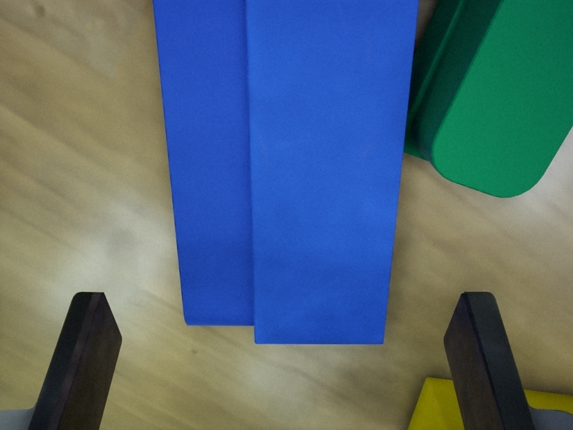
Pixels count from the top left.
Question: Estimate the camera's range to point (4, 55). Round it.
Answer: The depth is 6 inches.

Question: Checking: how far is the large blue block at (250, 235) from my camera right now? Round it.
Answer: Approximately 5 inches.

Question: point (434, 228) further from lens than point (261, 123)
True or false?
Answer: true

